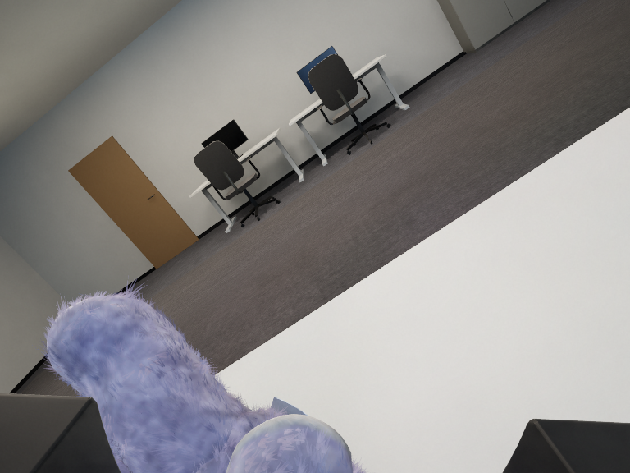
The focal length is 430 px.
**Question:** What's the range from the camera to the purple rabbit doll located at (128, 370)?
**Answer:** Approx. 18.9 centimetres

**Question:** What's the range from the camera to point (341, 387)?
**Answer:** Approx. 43.3 centimetres

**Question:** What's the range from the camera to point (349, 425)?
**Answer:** Approx. 38.2 centimetres

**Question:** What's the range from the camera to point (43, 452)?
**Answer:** Approx. 3.9 centimetres

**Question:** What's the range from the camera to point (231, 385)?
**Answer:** Approx. 57.7 centimetres

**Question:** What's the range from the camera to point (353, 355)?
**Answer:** Approx. 46.6 centimetres

